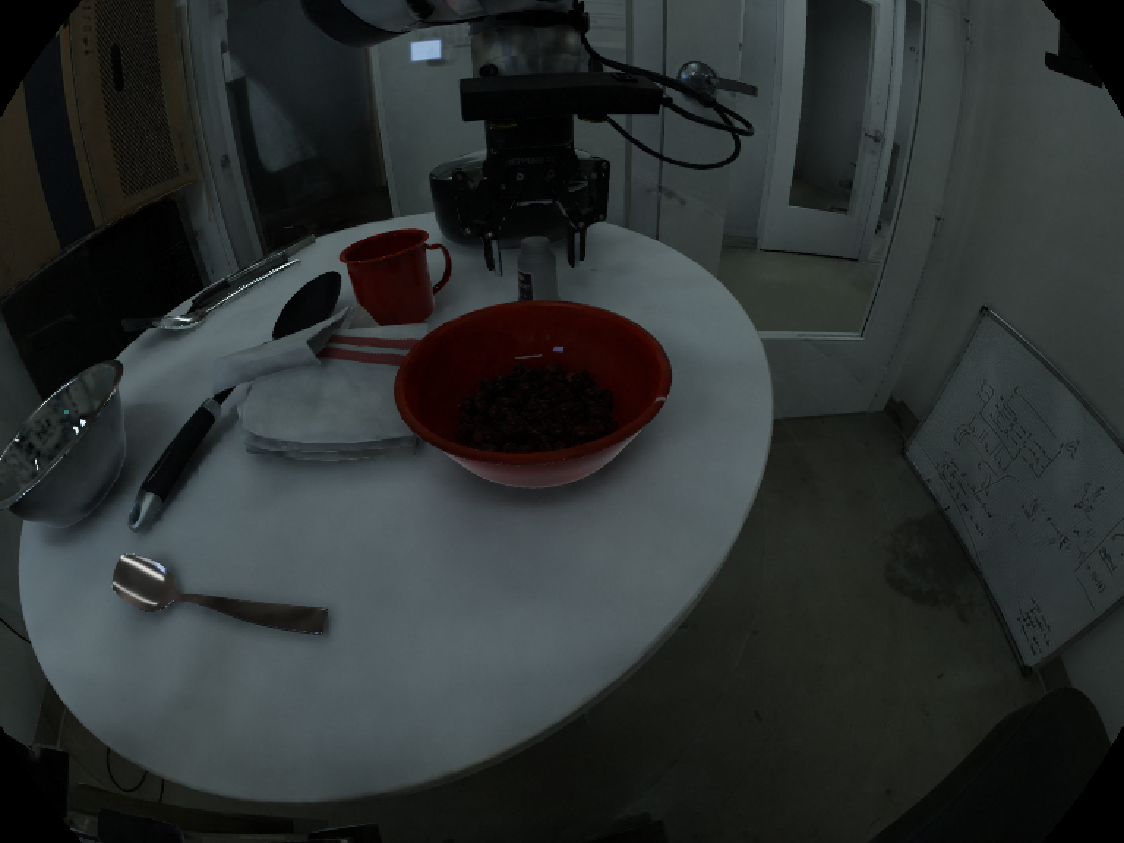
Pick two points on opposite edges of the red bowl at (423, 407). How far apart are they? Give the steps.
Physical size ≈ 15.2 cm
Opposite edges: (394, 393), (668, 393)
Size in the image = 668 - 394 = 274 px
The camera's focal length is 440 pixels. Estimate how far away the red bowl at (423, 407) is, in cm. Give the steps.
Distance from the camera = focal length × physical size / size in the image = 440 × 15.2 / 274 = 24.4 cm
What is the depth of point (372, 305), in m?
0.379
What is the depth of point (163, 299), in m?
0.693
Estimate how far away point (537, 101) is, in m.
0.223
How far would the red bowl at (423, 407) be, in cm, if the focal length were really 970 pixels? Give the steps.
Distance from the camera = focal length × physical size / size in the image = 970 × 15.2 / 274 = 53.8 cm
